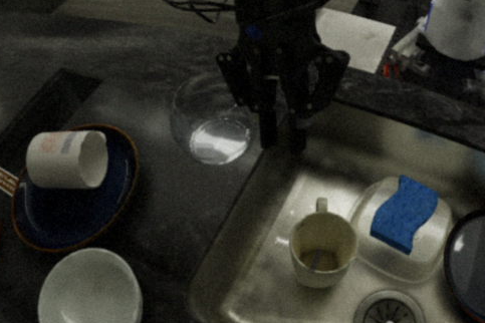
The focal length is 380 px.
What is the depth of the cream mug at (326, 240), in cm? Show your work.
True size ≈ 10.6 cm
Edges: (297, 276), (345, 219)
Apparent size = √((345 - 297)² + (276 - 219)²) = 75 px
Distance from the camera = focal length × true size / apparent size = 380 × 10.6 / 75 = 53.7 cm
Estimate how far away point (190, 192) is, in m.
0.509
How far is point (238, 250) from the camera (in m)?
0.585
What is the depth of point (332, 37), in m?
0.854
